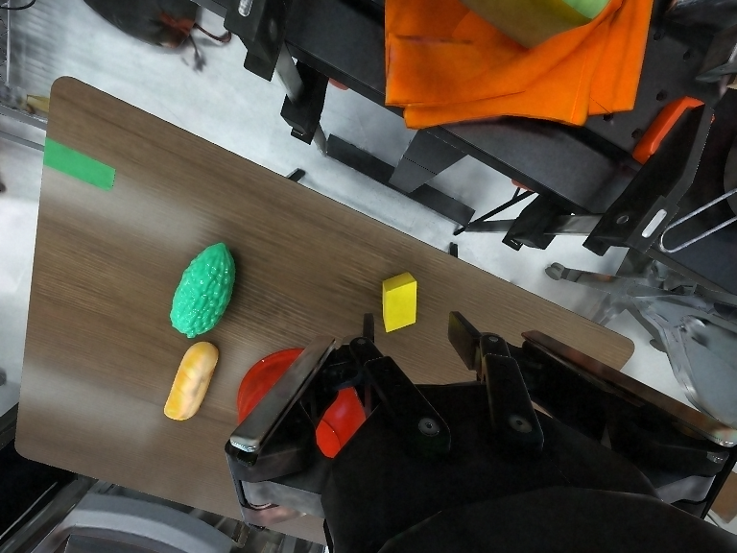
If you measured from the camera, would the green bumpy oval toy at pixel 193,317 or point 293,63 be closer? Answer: It looks like point 293,63 is nearer.
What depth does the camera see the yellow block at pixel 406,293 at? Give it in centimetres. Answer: It's about 19.7 cm away.
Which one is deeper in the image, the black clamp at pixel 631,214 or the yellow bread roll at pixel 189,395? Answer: The yellow bread roll, it's more distant.
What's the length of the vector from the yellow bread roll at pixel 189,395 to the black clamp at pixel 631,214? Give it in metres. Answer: It comes to 0.408 m.
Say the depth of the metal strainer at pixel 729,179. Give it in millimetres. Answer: It's about 168 mm away.
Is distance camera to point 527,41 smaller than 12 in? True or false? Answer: true
